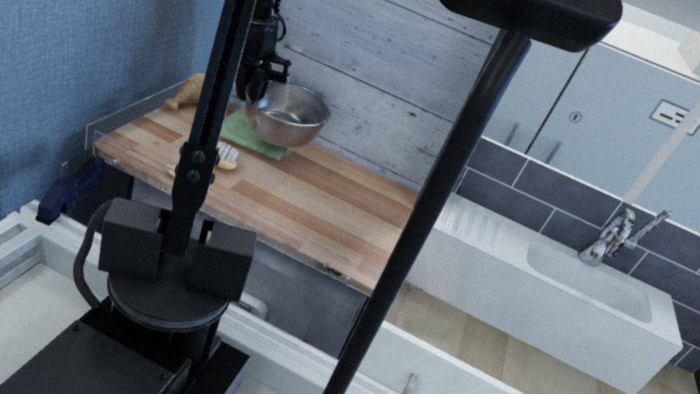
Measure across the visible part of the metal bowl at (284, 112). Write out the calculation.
Physical size ≈ 11.4 cm
Edge pixels: (245, 113), (331, 113)
Apparent size = 331 - 245 = 86 px
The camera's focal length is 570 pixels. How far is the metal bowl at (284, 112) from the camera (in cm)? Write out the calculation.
Distance = focal length × physical size / apparent size = 570 × 11.4 / 86 = 75.6 cm
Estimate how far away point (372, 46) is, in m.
0.752
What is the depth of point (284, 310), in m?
0.723
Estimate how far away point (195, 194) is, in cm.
40.5
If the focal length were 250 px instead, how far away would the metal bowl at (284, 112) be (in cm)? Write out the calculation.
Distance = focal length × physical size / apparent size = 250 × 11.4 / 86 = 33.1 cm
